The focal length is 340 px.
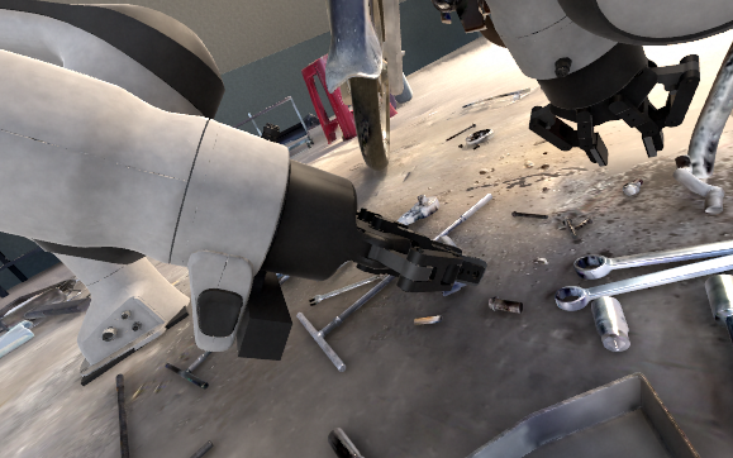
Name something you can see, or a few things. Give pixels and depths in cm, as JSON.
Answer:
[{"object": "large silver wrench", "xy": [686, 270], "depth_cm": 29.0}, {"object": "socket", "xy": [613, 332], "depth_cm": 25.6}]

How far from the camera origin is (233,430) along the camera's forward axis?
0.363 m

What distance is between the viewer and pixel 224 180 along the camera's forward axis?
17.4 cm

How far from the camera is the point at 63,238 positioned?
0.165 metres

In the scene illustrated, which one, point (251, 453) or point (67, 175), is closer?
point (67, 175)

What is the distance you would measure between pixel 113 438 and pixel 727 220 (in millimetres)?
736

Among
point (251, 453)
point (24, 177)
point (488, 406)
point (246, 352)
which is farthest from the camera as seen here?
point (251, 453)

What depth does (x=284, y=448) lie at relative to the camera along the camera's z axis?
315 millimetres

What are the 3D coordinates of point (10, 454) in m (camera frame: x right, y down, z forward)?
(-0.544, 0.346, 0.519)

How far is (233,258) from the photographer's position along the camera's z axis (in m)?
0.185

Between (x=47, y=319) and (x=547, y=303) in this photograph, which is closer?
(x=547, y=303)

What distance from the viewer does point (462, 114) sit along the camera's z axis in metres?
1.237

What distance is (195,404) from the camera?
1.416ft

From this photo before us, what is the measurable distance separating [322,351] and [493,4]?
1.246ft

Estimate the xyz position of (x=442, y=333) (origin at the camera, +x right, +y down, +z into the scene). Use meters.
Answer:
(0.079, 0.109, 0.357)

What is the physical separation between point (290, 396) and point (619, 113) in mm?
430

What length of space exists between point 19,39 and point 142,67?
0.092 metres

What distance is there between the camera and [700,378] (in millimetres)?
224
